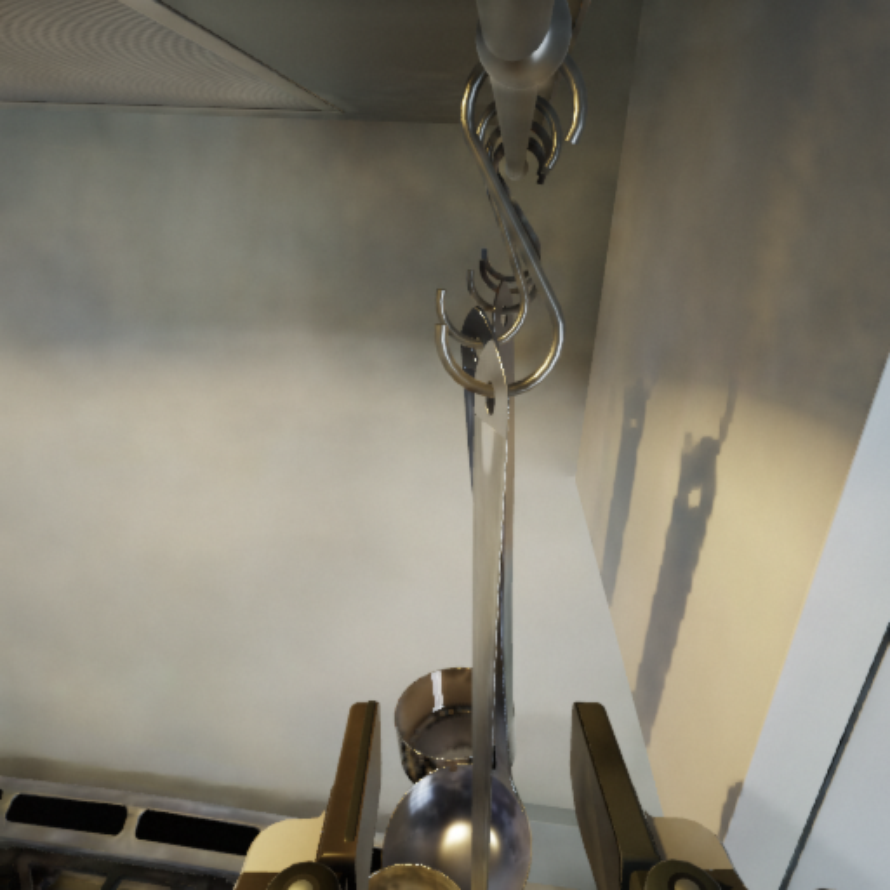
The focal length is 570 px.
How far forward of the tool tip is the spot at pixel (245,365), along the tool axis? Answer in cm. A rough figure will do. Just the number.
36
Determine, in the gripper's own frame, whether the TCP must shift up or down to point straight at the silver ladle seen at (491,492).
up
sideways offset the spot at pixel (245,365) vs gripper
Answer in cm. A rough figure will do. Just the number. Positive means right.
-17
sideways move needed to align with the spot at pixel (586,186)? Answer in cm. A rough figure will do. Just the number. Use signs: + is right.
9
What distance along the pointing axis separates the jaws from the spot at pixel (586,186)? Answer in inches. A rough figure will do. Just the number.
13
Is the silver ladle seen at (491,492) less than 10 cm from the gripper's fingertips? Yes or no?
yes
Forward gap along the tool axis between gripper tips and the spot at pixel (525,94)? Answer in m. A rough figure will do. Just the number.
0.01
